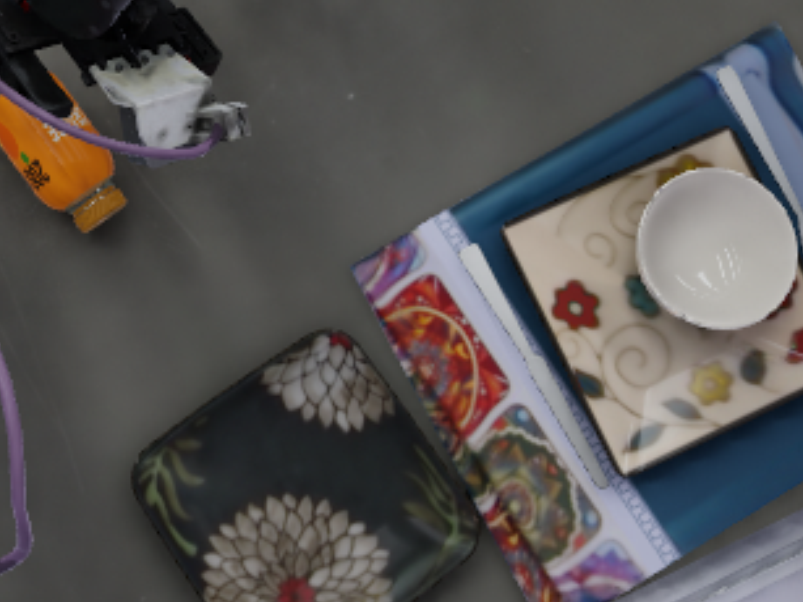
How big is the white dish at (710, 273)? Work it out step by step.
Actual size ≈ 11.7 cm
Edge pixels: (716, 167), (716, 329)
Size in the image = 329 − 167 = 162 px
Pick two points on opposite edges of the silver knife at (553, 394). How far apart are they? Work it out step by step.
Actual size ≈ 20.2 cm
Edge pixels: (465, 247), (609, 486)
Size in the image = √((609 − 465)² + (486 − 247)²) = 279 px
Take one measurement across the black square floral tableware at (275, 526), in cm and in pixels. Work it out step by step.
Actual size ≈ 19.6 cm
Edge pixels: (191, 586), (418, 427)
Size in the image = √((418 − 191)² + (586 − 427)²) = 277 px
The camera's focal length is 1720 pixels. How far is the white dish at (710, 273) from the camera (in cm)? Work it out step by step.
Distance = focal length × actual size ÷ size in the image = 1720 × 11.7 ÷ 162 = 124.2 cm
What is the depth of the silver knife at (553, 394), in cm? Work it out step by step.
Distance = focal length × actual size ÷ size in the image = 1720 × 20.2 ÷ 279 = 124.5 cm
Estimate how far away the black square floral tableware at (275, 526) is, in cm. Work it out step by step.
Distance = focal length × actual size ÷ size in the image = 1720 × 19.6 ÷ 277 = 121.7 cm
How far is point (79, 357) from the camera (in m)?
1.246
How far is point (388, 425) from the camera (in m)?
1.238
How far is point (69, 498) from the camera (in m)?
1.222
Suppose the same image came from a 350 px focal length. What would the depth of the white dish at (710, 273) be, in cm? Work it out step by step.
Distance = focal length × actual size ÷ size in the image = 350 × 11.7 ÷ 162 = 25.3 cm
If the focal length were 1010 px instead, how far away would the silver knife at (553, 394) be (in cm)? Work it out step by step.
Distance = focal length × actual size ÷ size in the image = 1010 × 20.2 ÷ 279 = 73.1 cm
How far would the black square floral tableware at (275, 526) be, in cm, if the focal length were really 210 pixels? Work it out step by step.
Distance = focal length × actual size ÷ size in the image = 210 × 19.6 ÷ 277 = 14.9 cm
